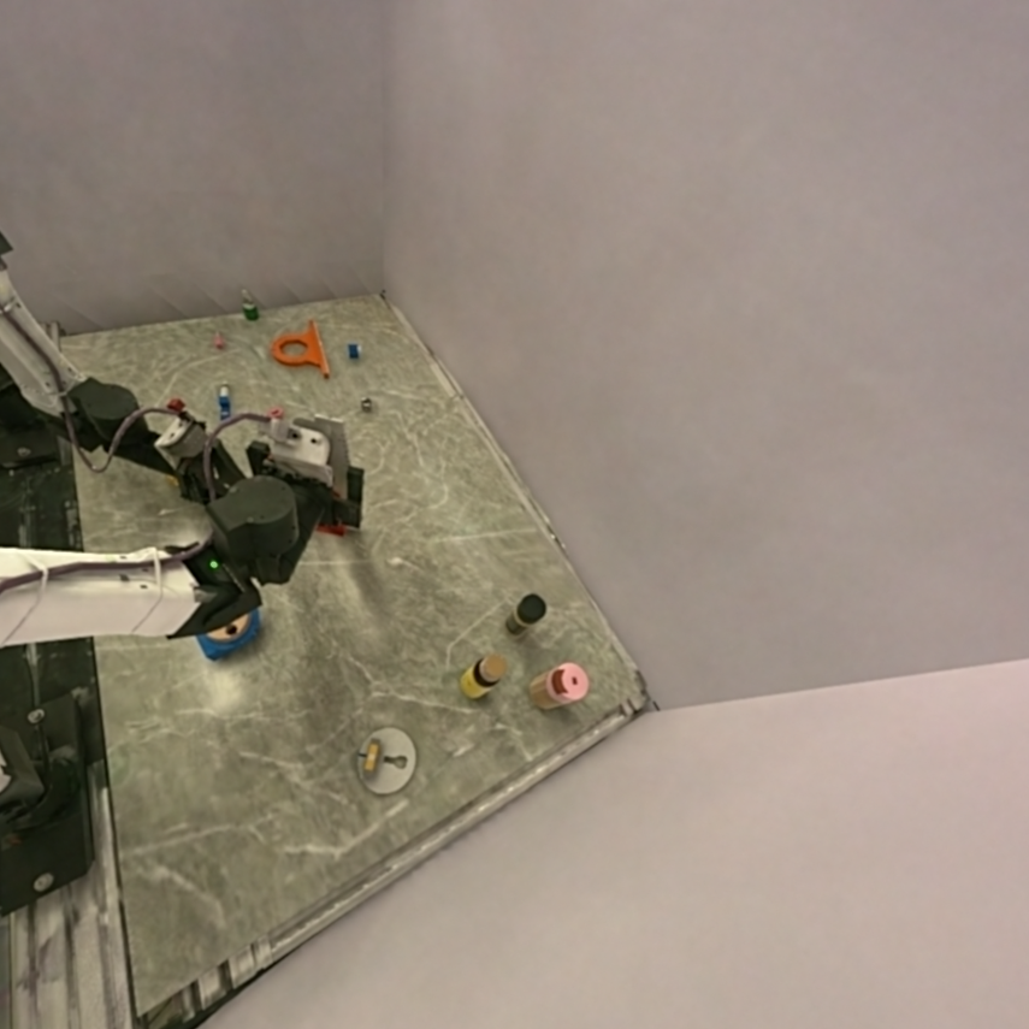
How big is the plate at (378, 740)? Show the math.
Real span ≈ 7.7 cm
Edges: (357, 760), (414, 760)
Apparent span = 414 - 357 = 57 px
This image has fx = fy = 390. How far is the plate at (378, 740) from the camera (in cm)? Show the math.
Distance = focal length · real span / apparent span = 390 · 7.7 / 57 = 52.7 cm
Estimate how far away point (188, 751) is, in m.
0.499
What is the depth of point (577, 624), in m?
0.674
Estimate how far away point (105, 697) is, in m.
0.513
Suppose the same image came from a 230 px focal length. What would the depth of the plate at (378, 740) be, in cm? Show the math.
Distance = focal length · real span / apparent span = 230 · 7.7 / 57 = 31.1 cm
